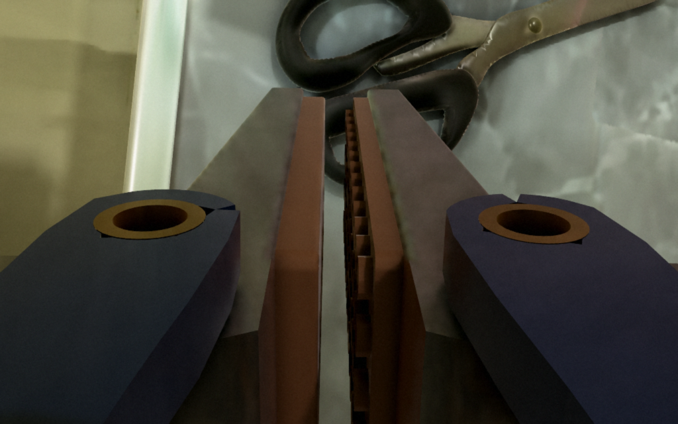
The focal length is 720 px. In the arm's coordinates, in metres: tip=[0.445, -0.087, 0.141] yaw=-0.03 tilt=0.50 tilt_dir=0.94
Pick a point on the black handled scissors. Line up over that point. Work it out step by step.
Black handled scissors: pixel (463, 34)
Going straight down, the gripper lands at: (192, 214)
Offset right in the image ≈ 0.105 m
Offset up in the image ≈ 0.074 m
Image right, in the arm's axes = (cos(yaw), sin(yaw)) = (cos(-0.03), sin(-0.03)) = (1.000, -0.030)
Image up, in the arm's axes = (-sin(yaw), cos(yaw)) = (0.030, 1.000)
Move = offset right × image right + offset up × image up = 0.105 × (1.000, -0.030) + 0.074 × (0.030, 1.000) = (0.107, 0.071) m
Goal = tip + move = (0.445, -0.087) + (0.107, 0.071) = (0.552, -0.016) m
Distance to move = √(0.107² + 0.071²) = 0.128 m
Lined up to begin with (within 0.02 m)? 0.128 ≥ 0.02, so no
